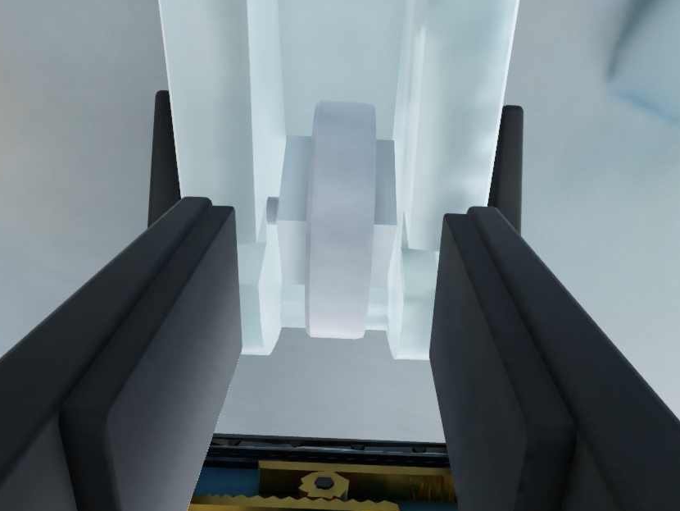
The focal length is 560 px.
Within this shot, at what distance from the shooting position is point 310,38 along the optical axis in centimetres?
10.2

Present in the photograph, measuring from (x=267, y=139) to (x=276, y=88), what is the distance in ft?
0.045

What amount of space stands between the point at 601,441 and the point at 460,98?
0.176 feet

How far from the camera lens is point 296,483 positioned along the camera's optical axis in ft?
0.400

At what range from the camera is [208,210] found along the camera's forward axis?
7.0 cm

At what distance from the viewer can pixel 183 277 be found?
0.053 m

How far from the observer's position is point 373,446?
13.8 cm

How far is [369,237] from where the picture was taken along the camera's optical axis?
0.249ft

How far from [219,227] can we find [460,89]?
0.037m

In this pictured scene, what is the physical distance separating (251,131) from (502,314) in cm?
4.6

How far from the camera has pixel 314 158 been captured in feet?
0.252

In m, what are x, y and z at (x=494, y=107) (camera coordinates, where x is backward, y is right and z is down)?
(-0.077, 0.021, -0.021)

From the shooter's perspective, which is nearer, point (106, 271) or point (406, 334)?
point (106, 271)

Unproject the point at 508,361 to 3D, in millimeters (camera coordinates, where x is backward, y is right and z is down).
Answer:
(-42, 13, 8)

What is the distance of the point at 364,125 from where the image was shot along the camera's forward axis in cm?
8.0

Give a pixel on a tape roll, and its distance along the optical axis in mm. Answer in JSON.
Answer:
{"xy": [351, 167], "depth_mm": 76}

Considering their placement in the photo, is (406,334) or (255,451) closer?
(406,334)

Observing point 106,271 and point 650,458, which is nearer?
point 650,458
